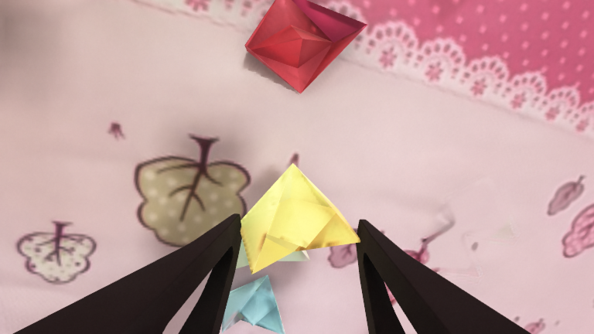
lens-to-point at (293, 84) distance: 14.6 cm
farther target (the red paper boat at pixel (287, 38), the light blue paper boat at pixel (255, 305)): the light blue paper boat
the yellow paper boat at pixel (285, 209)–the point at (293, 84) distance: 7.6 cm
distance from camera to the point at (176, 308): 6.1 cm
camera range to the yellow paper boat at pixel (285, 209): 11.6 cm
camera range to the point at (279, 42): 12.6 cm
